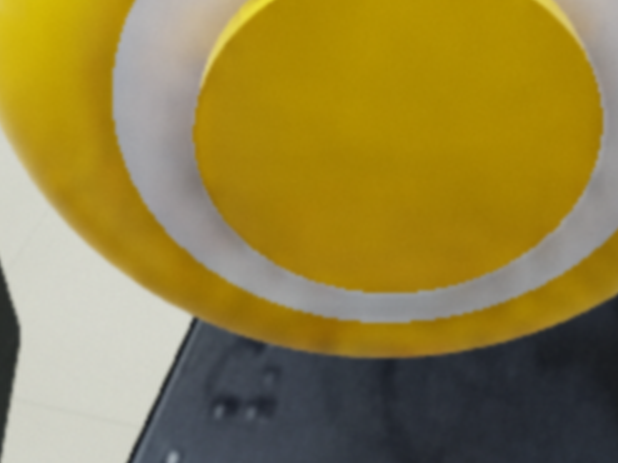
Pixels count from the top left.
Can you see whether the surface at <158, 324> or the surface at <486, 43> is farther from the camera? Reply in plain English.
In terms of distance to the camera, between the surface at <158, 324> and the surface at <486, 43> the larger belongs to the surface at <158, 324>.
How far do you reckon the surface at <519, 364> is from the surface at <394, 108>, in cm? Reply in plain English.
Taking depth into account, the surface at <519, 364> and the surface at <394, 108> are 26.5 cm apart.
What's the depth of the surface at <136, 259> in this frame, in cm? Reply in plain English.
From the look of it, the surface at <136, 259> is 13.3 cm from the camera.
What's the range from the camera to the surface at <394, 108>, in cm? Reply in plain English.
The distance from the camera to the surface at <394, 108> is 10.7 cm.
